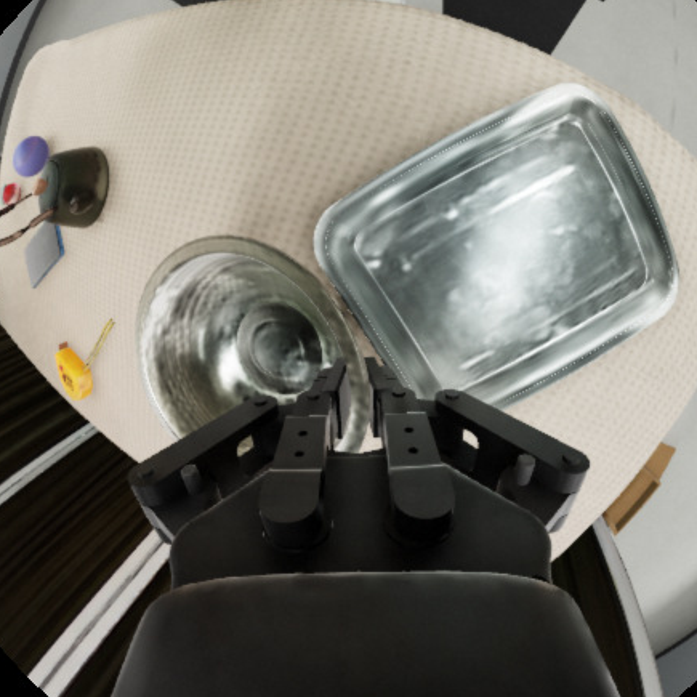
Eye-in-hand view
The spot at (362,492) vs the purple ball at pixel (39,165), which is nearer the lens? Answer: The spot at (362,492), I think.
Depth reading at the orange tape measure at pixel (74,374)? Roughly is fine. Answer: 36 cm.
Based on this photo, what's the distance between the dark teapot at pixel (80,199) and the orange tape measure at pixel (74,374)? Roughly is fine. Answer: Straight line: 25 cm.
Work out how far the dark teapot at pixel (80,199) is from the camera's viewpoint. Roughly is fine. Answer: Depth: 24 cm.
